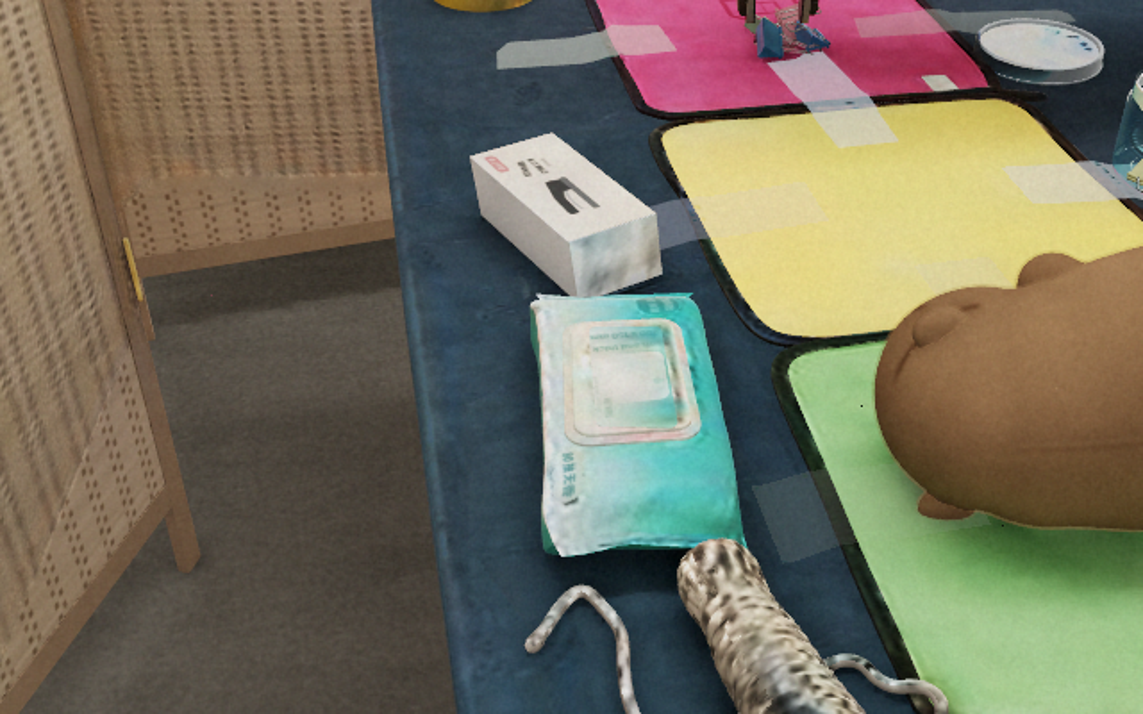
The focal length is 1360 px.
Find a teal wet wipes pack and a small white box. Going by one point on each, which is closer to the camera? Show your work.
Teal wet wipes pack: pixel (670, 438), depth ≈ 65.8 cm
Small white box: pixel (531, 174), depth ≈ 86.5 cm
Compare the depths: 65.8 < 86.5
Closer to the camera: teal wet wipes pack
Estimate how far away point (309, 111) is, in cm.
193.1
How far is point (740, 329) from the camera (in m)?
0.81
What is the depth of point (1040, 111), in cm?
102.6
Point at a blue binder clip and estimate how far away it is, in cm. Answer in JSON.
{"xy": [765, 45], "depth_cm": 109.4}
